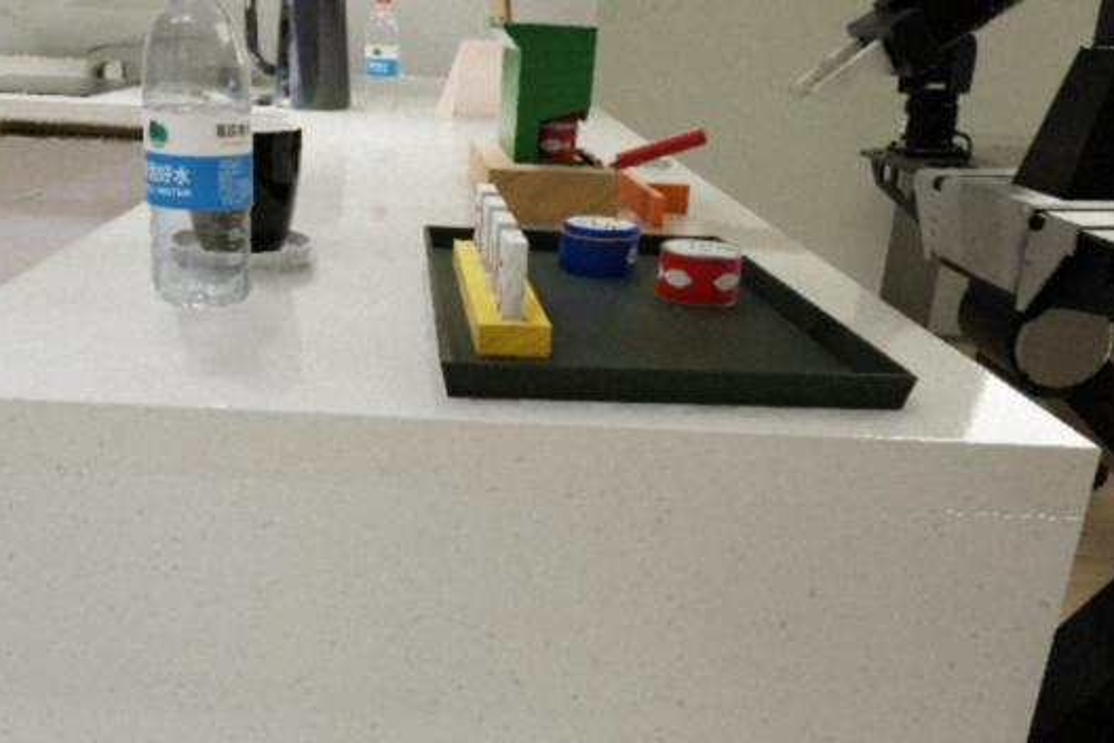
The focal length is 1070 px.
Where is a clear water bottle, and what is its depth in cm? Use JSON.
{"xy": [207, 220], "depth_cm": 63.9}
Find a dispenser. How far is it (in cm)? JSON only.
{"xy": [553, 85], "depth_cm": 99.3}
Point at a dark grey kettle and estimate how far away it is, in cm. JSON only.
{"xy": [321, 53], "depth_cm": 194.4}
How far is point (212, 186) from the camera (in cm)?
63.2
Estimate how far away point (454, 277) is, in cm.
76.1
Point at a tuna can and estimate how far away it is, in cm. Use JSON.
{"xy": [705, 267], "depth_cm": 70.1}
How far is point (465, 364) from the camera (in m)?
0.522
